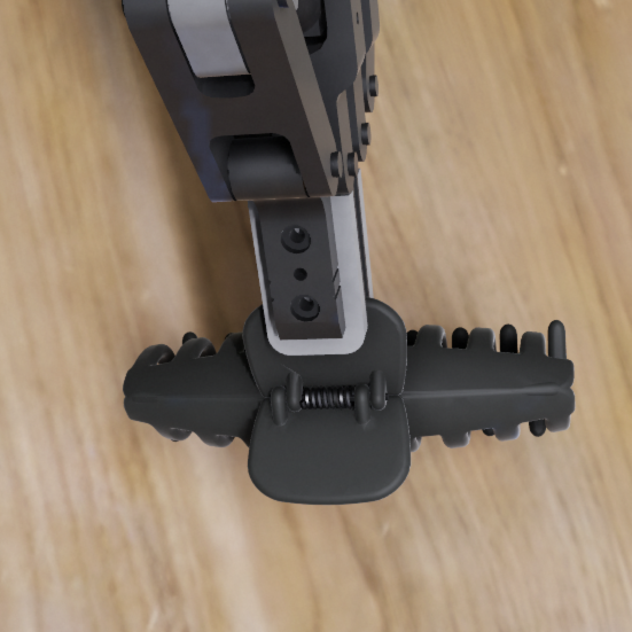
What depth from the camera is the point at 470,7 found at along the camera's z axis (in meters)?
0.437

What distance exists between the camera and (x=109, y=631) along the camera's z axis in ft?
1.221

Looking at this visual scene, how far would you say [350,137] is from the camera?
266mm

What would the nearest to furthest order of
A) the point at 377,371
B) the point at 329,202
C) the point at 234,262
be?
the point at 329,202 → the point at 377,371 → the point at 234,262

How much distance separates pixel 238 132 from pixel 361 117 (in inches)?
2.35

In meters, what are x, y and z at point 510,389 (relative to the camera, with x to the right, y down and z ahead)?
(0.045, 0.017, 0.296)

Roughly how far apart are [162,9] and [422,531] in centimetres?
21.6

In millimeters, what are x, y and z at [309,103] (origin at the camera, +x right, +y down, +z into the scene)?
(-1, -37, 225)

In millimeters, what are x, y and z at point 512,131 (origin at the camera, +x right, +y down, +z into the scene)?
(65, -61, 421)

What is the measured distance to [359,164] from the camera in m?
0.419

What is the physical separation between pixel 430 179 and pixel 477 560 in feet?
0.408

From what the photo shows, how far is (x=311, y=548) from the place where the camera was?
377 millimetres

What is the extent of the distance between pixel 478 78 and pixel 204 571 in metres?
0.186

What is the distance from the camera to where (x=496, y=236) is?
1.339 ft

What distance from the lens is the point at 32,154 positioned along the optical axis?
1.397 ft

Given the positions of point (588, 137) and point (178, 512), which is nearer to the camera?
point (178, 512)

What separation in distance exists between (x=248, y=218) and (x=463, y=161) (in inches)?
2.88

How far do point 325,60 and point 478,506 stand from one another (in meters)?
0.176

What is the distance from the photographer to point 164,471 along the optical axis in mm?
387

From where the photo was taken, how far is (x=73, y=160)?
42.4 cm

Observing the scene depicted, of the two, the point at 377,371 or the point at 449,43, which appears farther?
the point at 449,43

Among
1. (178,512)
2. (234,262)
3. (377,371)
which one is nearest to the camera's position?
(377,371)

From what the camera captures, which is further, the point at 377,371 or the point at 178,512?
the point at 178,512
